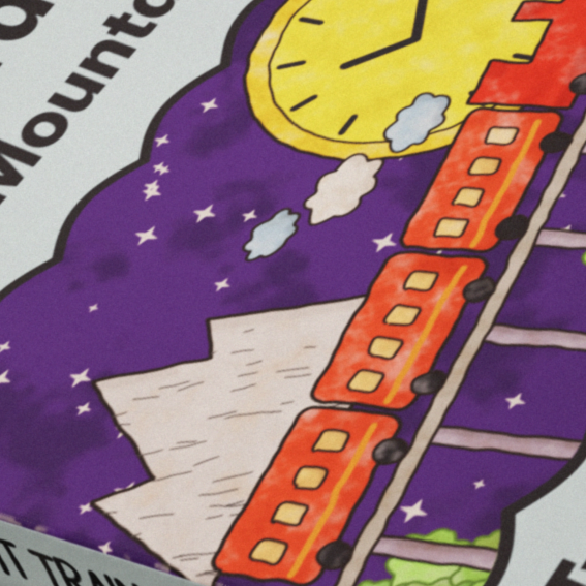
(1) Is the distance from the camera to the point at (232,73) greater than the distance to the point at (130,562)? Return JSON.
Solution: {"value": true}
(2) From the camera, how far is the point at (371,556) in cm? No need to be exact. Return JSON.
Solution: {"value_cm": 31}
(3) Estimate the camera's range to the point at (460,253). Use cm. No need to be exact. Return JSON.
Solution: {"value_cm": 35}
